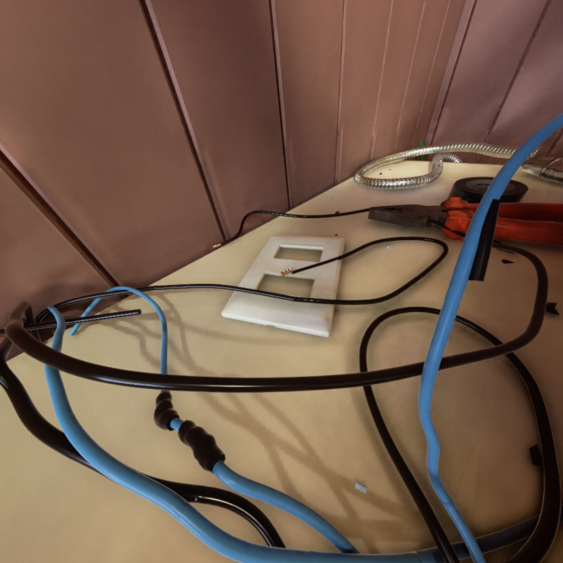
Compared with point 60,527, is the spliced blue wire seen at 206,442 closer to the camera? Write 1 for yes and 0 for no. 1
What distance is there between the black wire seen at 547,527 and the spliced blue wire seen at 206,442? About 0.111 metres.
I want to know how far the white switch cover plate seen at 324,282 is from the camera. About 0.158 metres.
